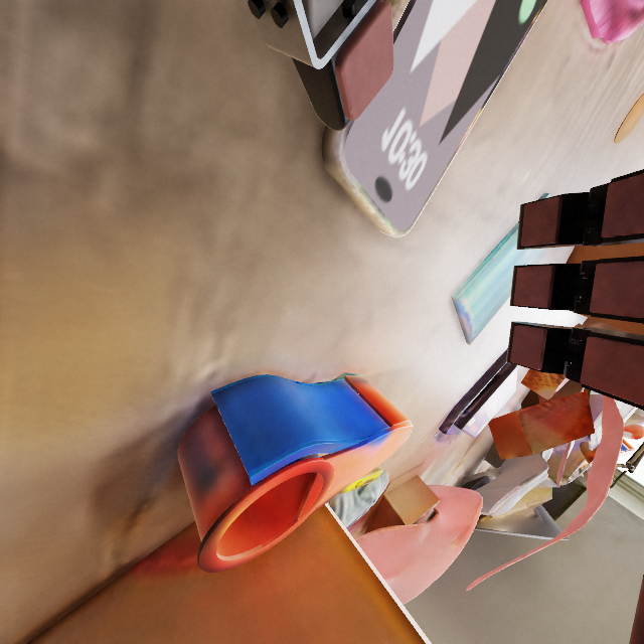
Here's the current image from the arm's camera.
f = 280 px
1. Say the depth of the point at column 265, row 322. In centimeters, please. Leave out the unit.
16.7
2. Which is at a greater distance from the camera, the purple pack seen at column 471, row 426 or the tape dispenser seen at column 247, row 466?
purple pack
3. What is the distance between the camera and the point at column 39, row 460 in centimeters? Leave out the unit.
13.2
4. Give the 3D distance separating the tape dispenser seen at column 247, row 466 and the purple pack seen at column 471, row 426. In centimeters, please. Leave out the unit.
54.9
5. Depth of the point at column 8, row 469 from the viewer in centimeters? Leave out the unit.
12.6
6. The point at column 196, row 638 and the point at column 605, row 114: how much farther off is the second one in centimeters? Leave out the unit.
9.8
7. What's the camera depth reading for the point at column 595, row 231 in centimeters? Leave out the unit.
14.2
